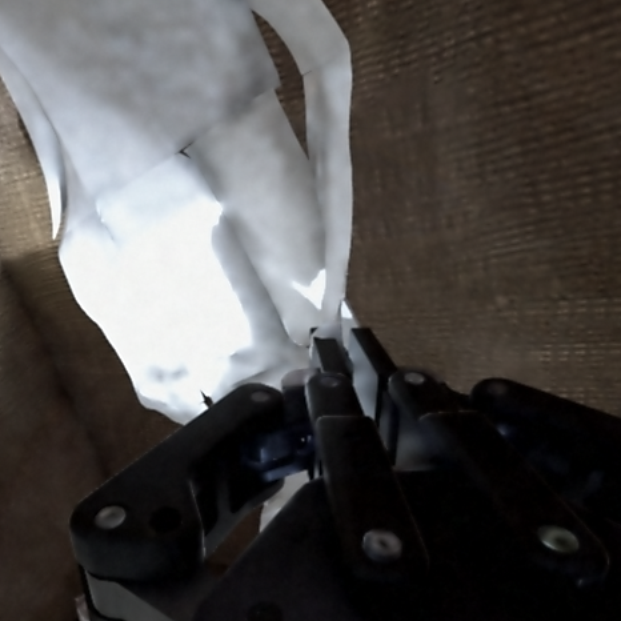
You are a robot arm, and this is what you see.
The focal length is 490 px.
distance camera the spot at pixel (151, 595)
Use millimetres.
73 mm.

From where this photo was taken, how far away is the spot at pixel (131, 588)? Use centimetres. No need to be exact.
7 cm.

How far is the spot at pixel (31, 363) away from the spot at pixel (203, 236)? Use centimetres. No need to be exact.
21 cm.

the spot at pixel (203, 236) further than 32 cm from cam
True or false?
False.

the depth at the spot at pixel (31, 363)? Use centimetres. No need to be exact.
33 cm.

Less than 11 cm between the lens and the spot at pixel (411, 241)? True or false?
False.

